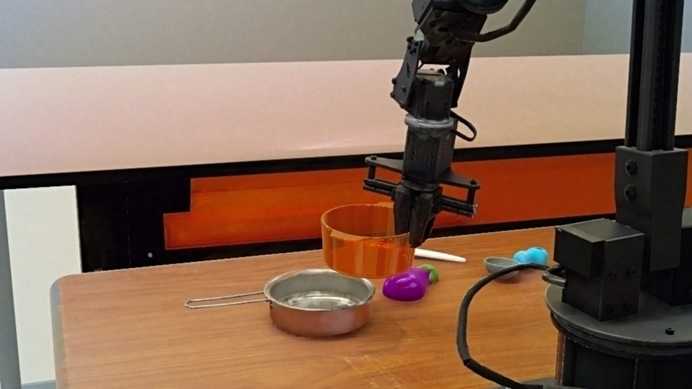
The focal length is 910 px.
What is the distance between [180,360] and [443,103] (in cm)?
29.6

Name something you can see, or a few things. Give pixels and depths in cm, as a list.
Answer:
- purple eggplant (404, 283): 86.2 cm
- silver pan (293, 294): 85.5 cm
- orange pot (349, 228): 83.0 cm

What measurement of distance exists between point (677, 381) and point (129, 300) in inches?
20.64

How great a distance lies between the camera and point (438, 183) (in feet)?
2.485

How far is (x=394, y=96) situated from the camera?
755mm

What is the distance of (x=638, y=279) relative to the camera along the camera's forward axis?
1.643ft

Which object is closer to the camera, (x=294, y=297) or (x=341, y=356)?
(x=341, y=356)

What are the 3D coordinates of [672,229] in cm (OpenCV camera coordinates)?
(17.8, 1.9, 50.0)

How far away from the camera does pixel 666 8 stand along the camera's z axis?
48.3 cm

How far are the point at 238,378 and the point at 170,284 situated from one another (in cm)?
21.3

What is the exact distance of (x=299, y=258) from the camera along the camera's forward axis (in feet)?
3.193

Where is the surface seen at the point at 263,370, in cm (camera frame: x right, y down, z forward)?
(-6.5, 13.9, 72.2)

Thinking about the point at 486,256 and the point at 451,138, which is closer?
the point at 451,138

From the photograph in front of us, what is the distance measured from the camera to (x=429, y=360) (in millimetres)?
744

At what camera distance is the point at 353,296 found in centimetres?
85.1

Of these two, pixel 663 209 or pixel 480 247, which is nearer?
pixel 663 209

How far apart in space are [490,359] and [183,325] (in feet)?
0.875

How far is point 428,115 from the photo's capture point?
729 millimetres
